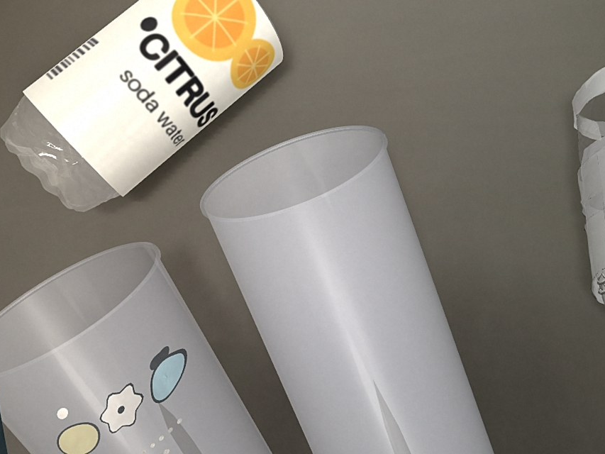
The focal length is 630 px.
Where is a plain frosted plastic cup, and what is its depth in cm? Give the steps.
Location: (379, 318)
Opposite edges: (263, 340), (433, 282)
Apparent size = sqrt((433 - 263)^2 + (340 - 282)^2) = 180 px
True size: about 6.6 cm
Depth = focal length * true size / apparent size = 630 * 6.6 / 180 = 23.1 cm
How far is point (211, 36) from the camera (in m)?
0.27
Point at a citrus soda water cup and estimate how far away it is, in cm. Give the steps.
Location: (74, 118)
Opposite edges: (97, 33), (188, 140)
Apparent size = sqrt((188 - 97)^2 + (140 - 33)^2) = 140 px
True size: about 5.8 cm
Depth = focal length * true size / apparent size = 630 * 5.8 / 140 = 26.1 cm
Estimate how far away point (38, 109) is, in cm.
25.3
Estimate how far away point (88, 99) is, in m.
0.25
